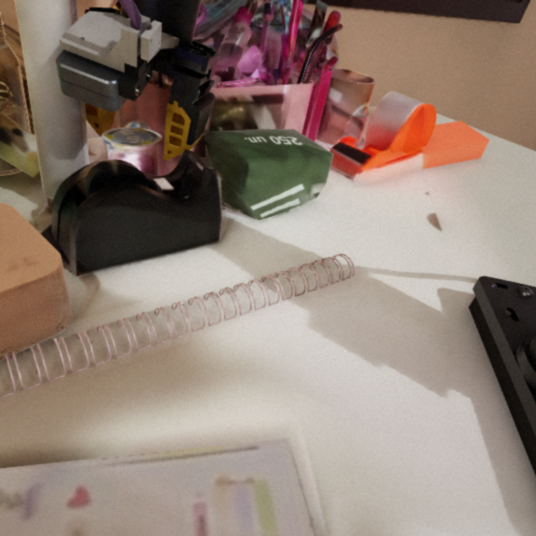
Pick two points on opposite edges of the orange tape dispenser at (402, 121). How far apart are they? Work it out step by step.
Real size ~ 10.7 cm
Opposite edges: (396, 92), (414, 171)
Size in pixels = sqrt((414 - 396)**2 + (171 - 92)**2) = 81 px
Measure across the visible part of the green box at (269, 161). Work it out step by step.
Real size ~ 9.1 cm
Opposite edges: (269, 129), (269, 217)
Size in pixels = 217 - 129 = 88 px
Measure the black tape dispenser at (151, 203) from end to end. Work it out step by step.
Real size ~ 13.6 cm
Opposite edges: (51, 227), (220, 187)
Size in pixels = sqrt((220 - 51)**2 + (227 - 187)**2) = 174 px
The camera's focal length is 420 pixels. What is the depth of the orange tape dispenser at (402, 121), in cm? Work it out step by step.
Depth = focal length * real size / size in pixels = 420 * 10.7 / 81 = 55.5 cm
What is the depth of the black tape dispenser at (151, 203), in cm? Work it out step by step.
Depth = focal length * real size / size in pixels = 420 * 13.6 / 174 = 32.8 cm
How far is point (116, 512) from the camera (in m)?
0.173
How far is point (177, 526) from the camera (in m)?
0.172
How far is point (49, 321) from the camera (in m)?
0.248
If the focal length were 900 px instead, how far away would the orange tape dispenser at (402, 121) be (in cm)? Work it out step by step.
Depth = focal length * real size / size in pixels = 900 * 10.7 / 81 = 118.9 cm
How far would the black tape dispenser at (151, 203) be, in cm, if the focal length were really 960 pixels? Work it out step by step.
Depth = focal length * real size / size in pixels = 960 * 13.6 / 174 = 75.0 cm
